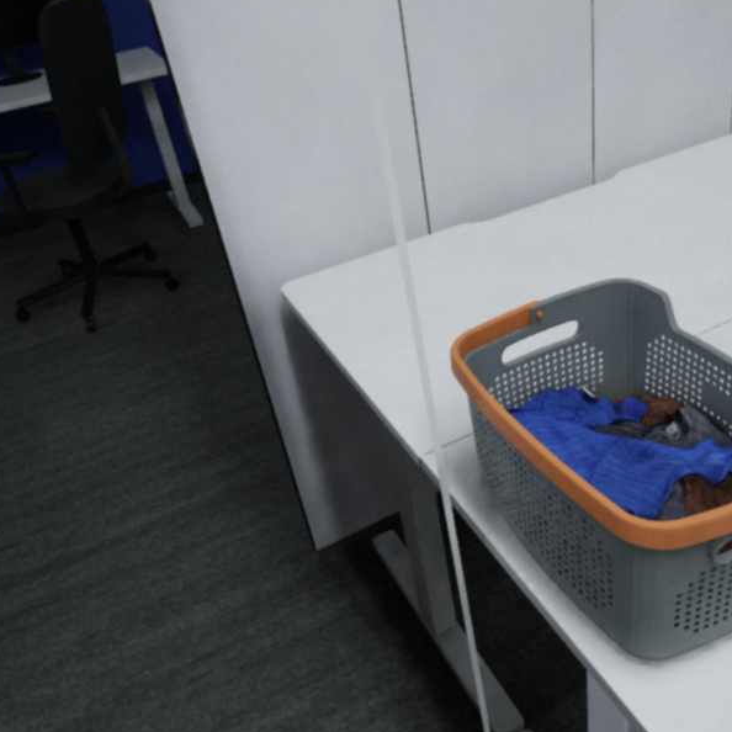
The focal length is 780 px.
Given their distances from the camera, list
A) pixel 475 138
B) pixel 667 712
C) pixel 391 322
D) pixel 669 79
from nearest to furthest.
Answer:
pixel 667 712 < pixel 391 322 < pixel 475 138 < pixel 669 79

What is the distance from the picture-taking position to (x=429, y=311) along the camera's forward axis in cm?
131.1

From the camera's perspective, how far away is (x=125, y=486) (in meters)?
2.271

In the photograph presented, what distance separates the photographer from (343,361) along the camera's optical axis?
1226mm

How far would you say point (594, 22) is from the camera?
1.523m

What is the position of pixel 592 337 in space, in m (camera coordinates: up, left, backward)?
(0.036, -0.279, -0.938)

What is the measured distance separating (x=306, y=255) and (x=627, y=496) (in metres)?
0.913

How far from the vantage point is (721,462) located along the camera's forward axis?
0.769 m

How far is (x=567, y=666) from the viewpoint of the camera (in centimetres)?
153.7

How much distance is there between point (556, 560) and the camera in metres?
0.758

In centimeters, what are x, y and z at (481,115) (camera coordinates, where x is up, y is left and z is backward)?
(49.7, -23.0, -152.9)

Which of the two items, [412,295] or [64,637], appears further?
[64,637]

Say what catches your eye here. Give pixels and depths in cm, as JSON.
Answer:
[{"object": "grey perforated basket", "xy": [640, 576], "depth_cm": 63.4}]

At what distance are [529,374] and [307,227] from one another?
691 mm

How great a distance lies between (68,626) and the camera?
6.156 feet

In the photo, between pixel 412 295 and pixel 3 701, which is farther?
pixel 3 701

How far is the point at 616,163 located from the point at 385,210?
0.569 meters

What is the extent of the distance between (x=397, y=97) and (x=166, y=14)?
422mm
